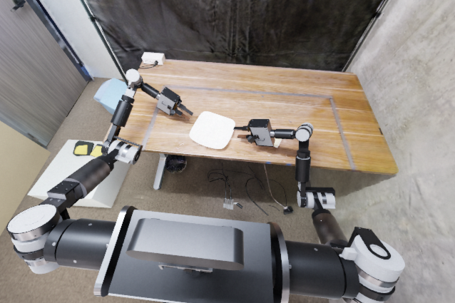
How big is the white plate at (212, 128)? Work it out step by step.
Real size ~ 21.1 cm
Edges: (194, 124), (230, 136)
Size in pixels = sqrt((230 - 194)**2 + (136 - 124)**2) = 38 px
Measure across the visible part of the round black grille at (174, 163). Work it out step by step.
Real size ~ 21.3 cm
Edges: (164, 162), (185, 165)
Size in pixels = sqrt((185 - 164)**2 + (165 - 162)**2) = 21 px
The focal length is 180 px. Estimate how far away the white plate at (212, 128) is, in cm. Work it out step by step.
Depth = focal length * real size / size in pixels = 180 * 21.1 / 38 = 99.9 cm
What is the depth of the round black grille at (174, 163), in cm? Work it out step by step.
Depth = focal length * real size / size in pixels = 180 * 21.3 / 21 = 182.6 cm
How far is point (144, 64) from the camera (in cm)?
127.8
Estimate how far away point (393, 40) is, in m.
1.001
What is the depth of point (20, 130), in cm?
164.3
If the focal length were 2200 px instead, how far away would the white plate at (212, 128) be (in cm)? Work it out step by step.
Depth = focal length * real size / size in pixels = 2200 * 21.1 / 38 = 1221.6 cm
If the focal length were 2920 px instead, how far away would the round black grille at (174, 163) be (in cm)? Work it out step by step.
Depth = focal length * real size / size in pixels = 2920 * 21.3 / 21 = 2961.7 cm
